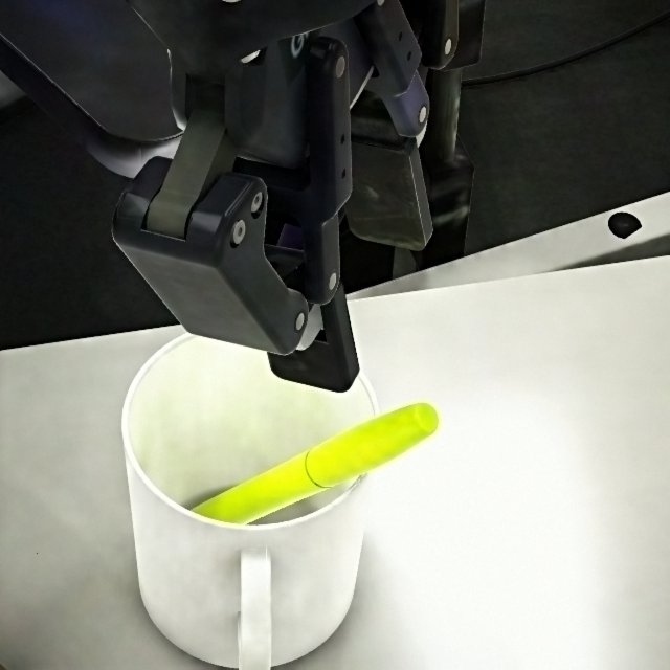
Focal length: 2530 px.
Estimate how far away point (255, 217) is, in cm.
54.6
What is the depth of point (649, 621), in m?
0.76
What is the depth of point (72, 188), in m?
2.26
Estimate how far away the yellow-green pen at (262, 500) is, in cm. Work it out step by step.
Physical size ≈ 1.1 cm
Endpoints: (251, 478), (269, 513)
Size in pixels = √((269 − 251)² + (513 − 478)²) = 39 px
Distance from the camera = focal length × physical size / size in pixels = 2530 × 1.1 / 39 = 71.4 cm
